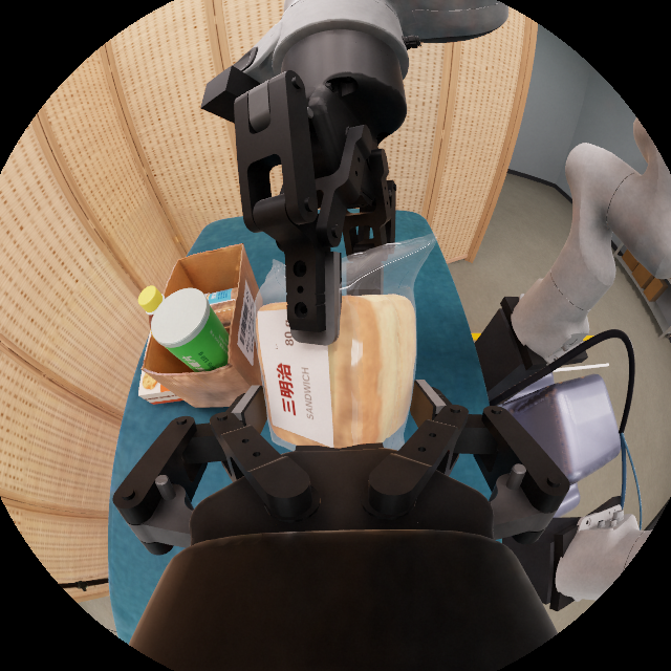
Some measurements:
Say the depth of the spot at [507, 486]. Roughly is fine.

2 in.

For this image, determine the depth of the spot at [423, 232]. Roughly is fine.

25 in.

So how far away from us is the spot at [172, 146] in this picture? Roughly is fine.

31 in.

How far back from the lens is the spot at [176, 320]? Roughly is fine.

9 in.

